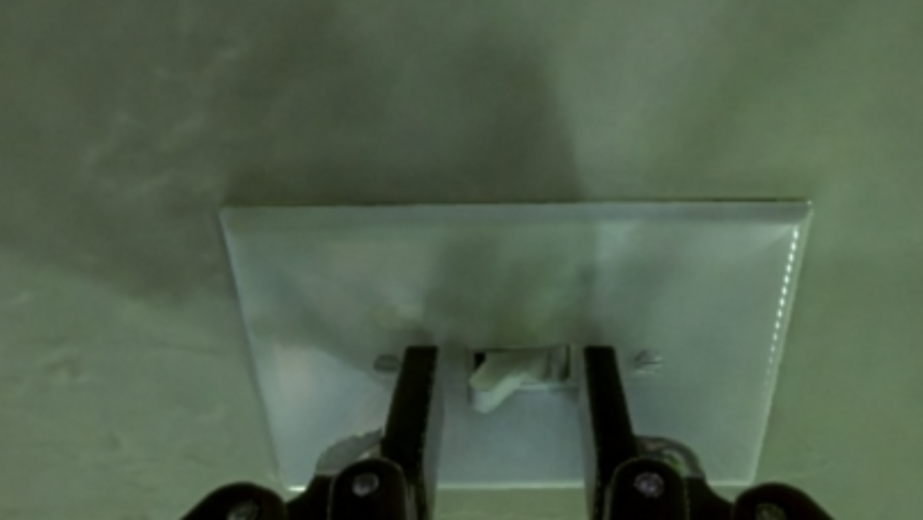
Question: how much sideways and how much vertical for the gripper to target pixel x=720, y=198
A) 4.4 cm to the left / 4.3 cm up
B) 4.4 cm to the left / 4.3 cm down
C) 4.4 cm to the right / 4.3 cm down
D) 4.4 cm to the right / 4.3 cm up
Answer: D) 4.4 cm to the right / 4.3 cm up

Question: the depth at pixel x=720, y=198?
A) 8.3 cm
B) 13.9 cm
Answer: B) 13.9 cm

